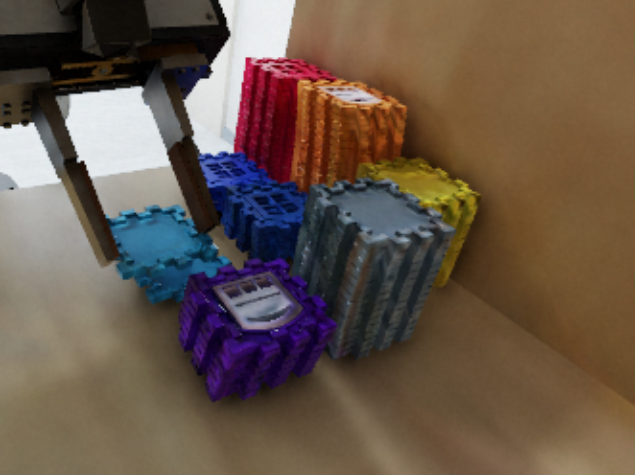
Guess how far the point at (474, 98) is from the lens. Reply in plain English.
Around 263 millimeters.
Which is farther out, the point at (131, 163) or the point at (259, 194)? Reply in plain English.
The point at (131, 163) is deeper.
If you measured straight from the point at (472, 380) to the point at (219, 257) with a ruler, what would you get? Reply in plain English.
Straight line: 145 millimeters.
Of the point at (110, 324) and the point at (219, 257), which has the smaller depth? Reply in plain English.
That's the point at (110, 324).
